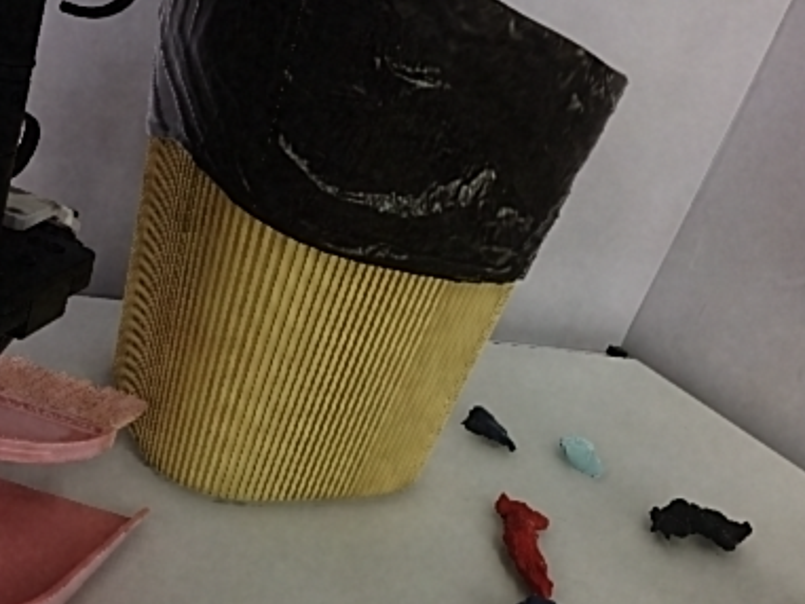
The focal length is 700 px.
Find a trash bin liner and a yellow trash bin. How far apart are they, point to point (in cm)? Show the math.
Trash bin liner: pixel (470, 151), depth ≈ 35.4 cm
Yellow trash bin: pixel (235, 313), depth ≈ 36.2 cm
Gap across the image ≈ 14.6 cm
Depth gap = 36.2 - 35.4 = 0.8 cm
Straight-line distance = sqrt(gap across the image^2 + depth gap^2) = sqrt(14.6^2 + 0.8^2) = 14.6 cm
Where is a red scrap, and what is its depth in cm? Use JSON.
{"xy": [533, 564], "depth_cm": 44.4}
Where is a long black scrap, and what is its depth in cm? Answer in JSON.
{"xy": [691, 522], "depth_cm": 59.3}
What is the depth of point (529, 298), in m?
0.968
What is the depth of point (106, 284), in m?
0.628
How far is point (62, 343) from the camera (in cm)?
50.1
